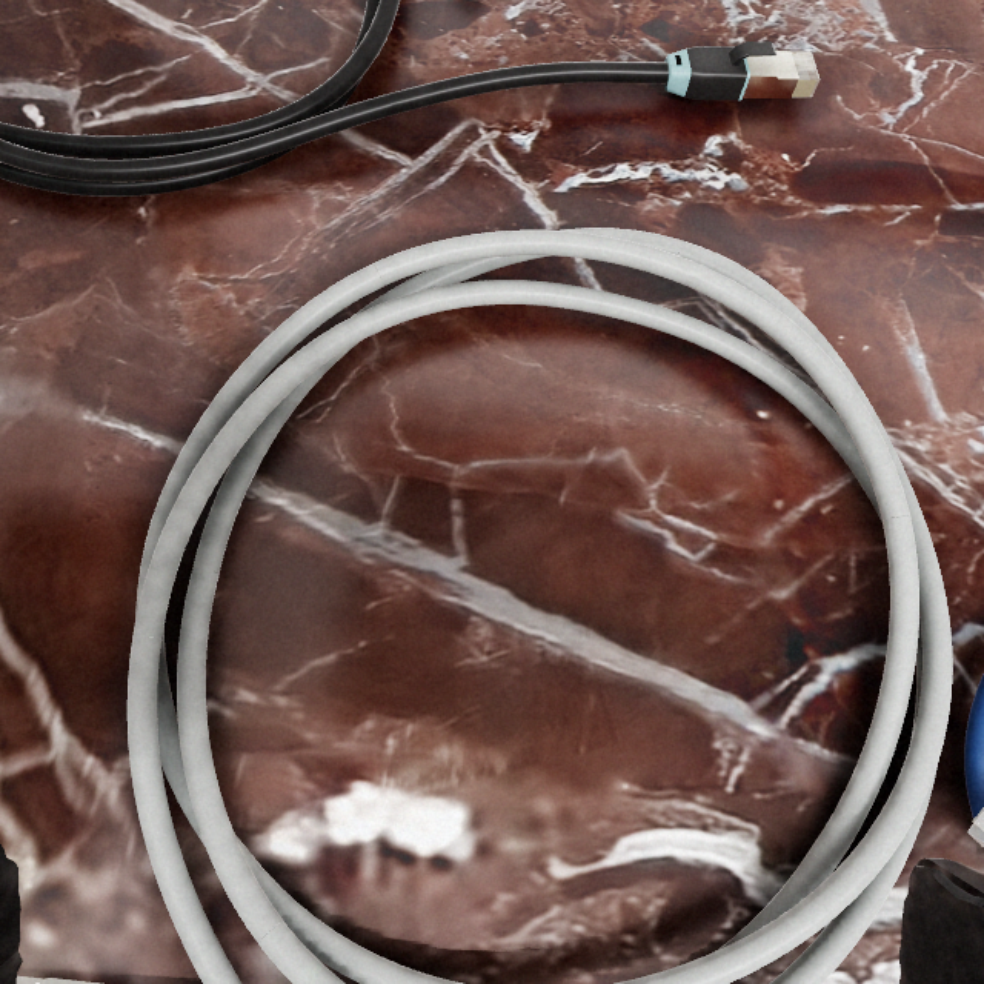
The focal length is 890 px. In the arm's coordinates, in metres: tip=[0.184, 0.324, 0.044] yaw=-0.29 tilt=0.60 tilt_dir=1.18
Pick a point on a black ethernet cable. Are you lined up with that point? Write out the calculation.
Black ethernet cable: pixel (691, 74)
Going straight down, the gripper lands at: (442, 857)
Error right in the image ≈ 0.069 m
Error up in the image ≈ 0.207 m
Image right, in the arm's axes = (cos(yaw), sin(yaw)) = (cos(-0.29), sin(-0.29)) = (0.958, -0.286)
Image up, in the arm's axes = (-sin(yaw), cos(yaw)) = (0.286, 0.958)
Move = error right × image right + error up × image up = 0.069 × (0.958, -0.286) + 0.207 × (0.286, 0.958) = (0.125, 0.179) m
Goal = tip + move = (0.184, 0.324) + (0.125, 0.179) = (0.309, 0.503) m
Length of the move = √(0.125² + 0.179²) = 0.218 m
Lined up (within 0.02 m)? 0.218 ≥ 0.02, so no
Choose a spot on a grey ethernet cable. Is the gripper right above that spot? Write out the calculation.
Grey ethernet cable: pixel (814, 892)
Going straight down, the gripper lands at: (442, 857)
Error right in the image ≈ 0.077 m
Error up in the image ≈ -0.006 m
Image right, in the arm's axes = (cos(yaw), sin(yaw)) = (cos(-0.29), sin(-0.29)) = (0.958, -0.286)
Image up, in the arm's axes = (-sin(yaw), cos(yaw)) = (0.286, 0.958)
Move = error right × image right + error up × image up = 0.077 × (0.958, -0.286) + (-0.006) × (0.286, 0.958) = (0.072, -0.028) m
Goal = tip + move = (0.184, 0.324) + (0.072, -0.028) = (0.256, 0.296) m
Length of the move = √(0.072² + (-0.028)²) = 0.077 m
Lined up (within 0.02 m)? 0.077 ≥ 0.02, so no
